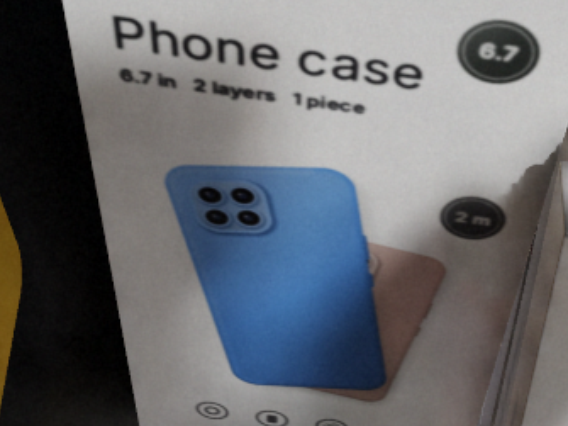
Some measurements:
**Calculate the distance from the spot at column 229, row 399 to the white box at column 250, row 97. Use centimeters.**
10.4

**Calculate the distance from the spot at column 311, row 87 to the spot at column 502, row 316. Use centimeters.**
7.2

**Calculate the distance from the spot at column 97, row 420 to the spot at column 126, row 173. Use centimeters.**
13.5

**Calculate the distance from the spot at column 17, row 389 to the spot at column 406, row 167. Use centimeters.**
11.8

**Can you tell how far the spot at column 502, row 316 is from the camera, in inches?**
8.1

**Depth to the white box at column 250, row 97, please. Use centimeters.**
17.1

